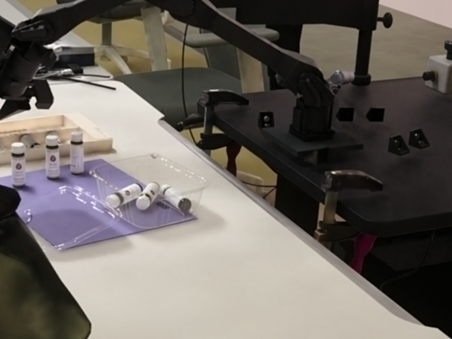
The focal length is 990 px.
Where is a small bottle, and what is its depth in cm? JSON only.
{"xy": [54, 165], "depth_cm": 177.3}
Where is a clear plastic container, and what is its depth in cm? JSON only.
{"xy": [57, 227], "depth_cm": 155.5}
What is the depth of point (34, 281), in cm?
83.2
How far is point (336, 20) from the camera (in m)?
2.195
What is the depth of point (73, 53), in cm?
250.3
